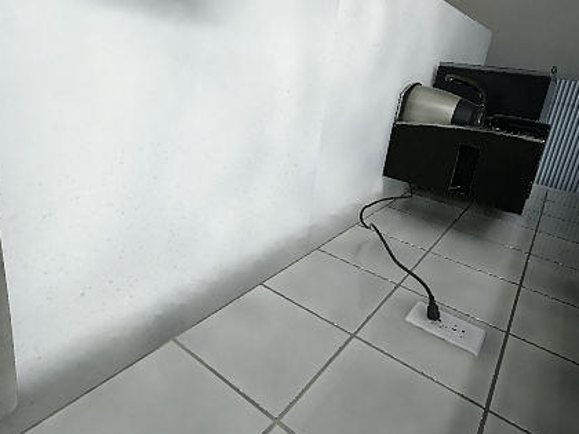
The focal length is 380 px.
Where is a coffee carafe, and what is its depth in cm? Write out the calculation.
Position in the image: (433, 106)
Opposite edges: (408, 97), (485, 102)
Apparent size = sqrt((485 - 408)^2 + (102 - 97)^2) = 77 px
Actual size ≈ 20.5 cm
Depth = focal length * actual size / apparent size = 380 * 20.5 / 77 = 101.2 cm
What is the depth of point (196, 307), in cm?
59.7
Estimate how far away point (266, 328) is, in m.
0.610
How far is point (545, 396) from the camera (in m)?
0.541
